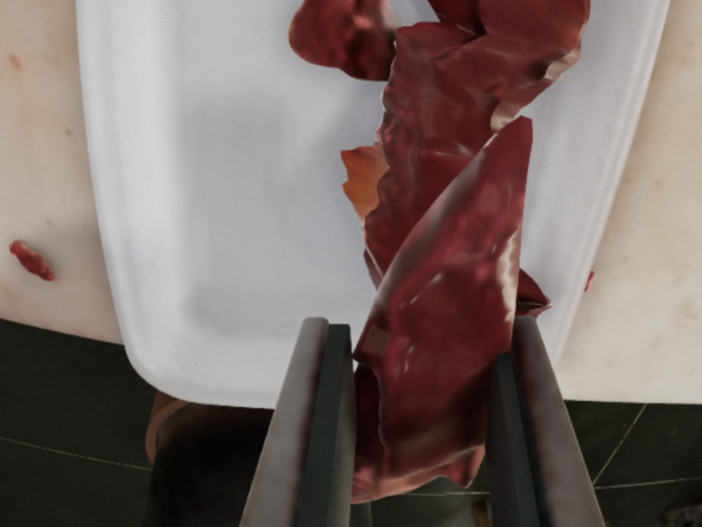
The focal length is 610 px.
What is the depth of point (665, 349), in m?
0.233
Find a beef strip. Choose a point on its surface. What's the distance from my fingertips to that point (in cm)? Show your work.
Where the fingertips would meet: pixel (419, 373), depth ~ 9.2 cm
Beef strip: pixel (431, 409), depth ~ 8.1 cm
Forward = object depth - fingertip depth = 8.1 - 9.2 = -1.1 cm
Right of the fingertips ~ 0.2 cm
Down from the fingertips ~ 0.2 cm
Distance = sqrt(forward**2 + right**2 + down**2) = sqrt((-1.1)**2 + 0.2**2 + 0.2**2) = 1.1 cm
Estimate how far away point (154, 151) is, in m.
0.160
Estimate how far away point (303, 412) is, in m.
0.070
